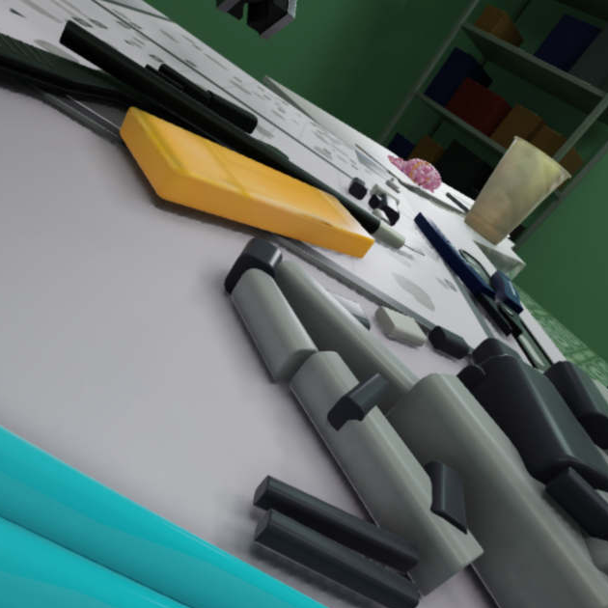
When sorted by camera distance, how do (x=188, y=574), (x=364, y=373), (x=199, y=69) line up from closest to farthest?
(x=188, y=574) < (x=364, y=373) < (x=199, y=69)

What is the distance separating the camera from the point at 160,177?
11.3 centimetres

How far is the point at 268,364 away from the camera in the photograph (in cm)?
8.5

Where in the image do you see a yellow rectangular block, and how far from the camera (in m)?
[179,160], 0.115 m

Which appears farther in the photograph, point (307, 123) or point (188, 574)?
point (307, 123)

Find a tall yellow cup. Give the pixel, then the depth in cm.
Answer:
[521, 170], 95.1 cm

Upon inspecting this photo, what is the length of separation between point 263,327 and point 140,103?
0.105 meters

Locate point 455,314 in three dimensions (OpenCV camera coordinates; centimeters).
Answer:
(6.3, 0.4, 18.8)

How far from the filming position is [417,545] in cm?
6.3

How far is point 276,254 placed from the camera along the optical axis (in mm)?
104

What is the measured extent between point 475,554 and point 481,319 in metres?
0.159

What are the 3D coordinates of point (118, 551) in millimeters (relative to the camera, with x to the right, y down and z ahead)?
(-17, 23, 42)

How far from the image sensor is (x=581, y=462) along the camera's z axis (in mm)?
72

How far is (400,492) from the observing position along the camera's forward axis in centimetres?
6.6

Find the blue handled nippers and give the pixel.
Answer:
(508, 318)

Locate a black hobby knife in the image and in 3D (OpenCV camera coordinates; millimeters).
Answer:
(213, 127), at (-31, -61, 160)

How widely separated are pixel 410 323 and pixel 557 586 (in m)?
0.085

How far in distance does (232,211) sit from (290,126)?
0.239 metres

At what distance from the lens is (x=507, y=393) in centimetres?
8.9

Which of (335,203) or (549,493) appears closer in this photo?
(549,493)

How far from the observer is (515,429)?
8.1cm
